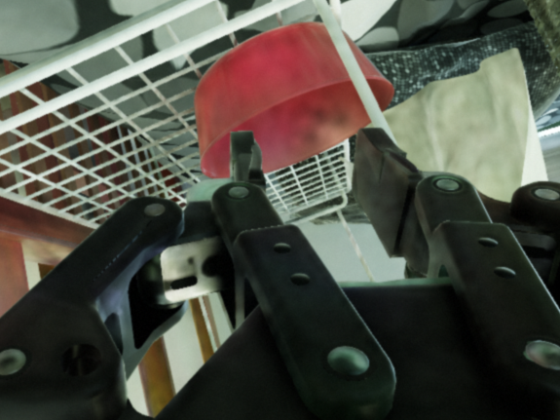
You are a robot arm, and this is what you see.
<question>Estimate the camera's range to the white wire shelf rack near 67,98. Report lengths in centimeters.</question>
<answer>26.7 centimetres</answer>
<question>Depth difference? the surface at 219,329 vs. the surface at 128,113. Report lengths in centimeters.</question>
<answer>94.7 centimetres</answer>
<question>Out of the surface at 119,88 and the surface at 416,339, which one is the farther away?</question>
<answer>The surface at 119,88</answer>
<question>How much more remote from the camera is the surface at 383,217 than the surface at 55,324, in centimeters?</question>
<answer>6.9 centimetres</answer>
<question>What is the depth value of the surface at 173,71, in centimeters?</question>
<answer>58.7 centimetres</answer>
